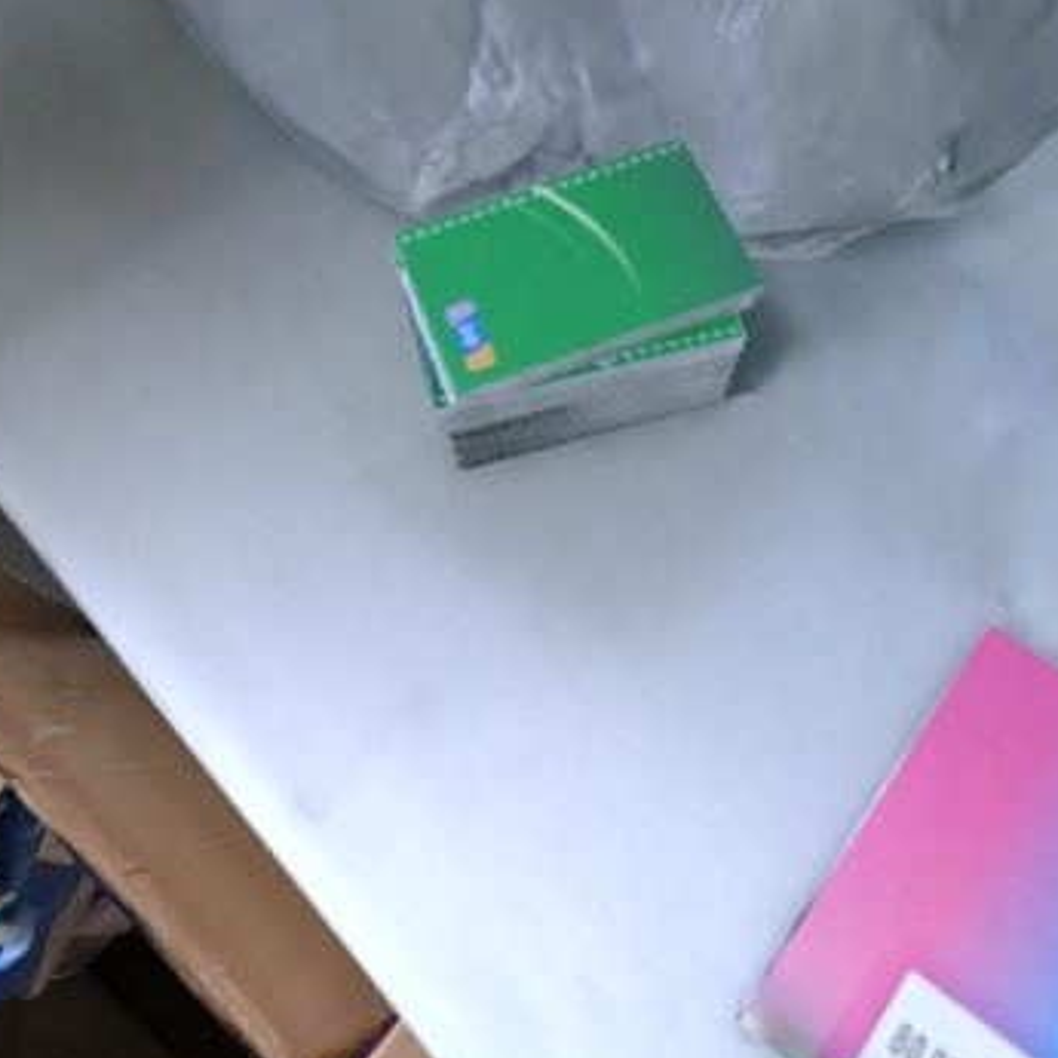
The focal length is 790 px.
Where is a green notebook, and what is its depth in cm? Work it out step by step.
Position in the image: (648, 240)
Endpoints: (426, 318), (724, 211)
Apparent size = sqrt((724 - 426)^2 + (318 - 211)^2) = 317 px
Real size ≈ 13.0 cm
Depth = focal length * real size / apparent size = 790 * 13.0 / 317 = 32.4 cm
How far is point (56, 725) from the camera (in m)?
0.387
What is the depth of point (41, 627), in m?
0.453
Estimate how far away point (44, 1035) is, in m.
0.639
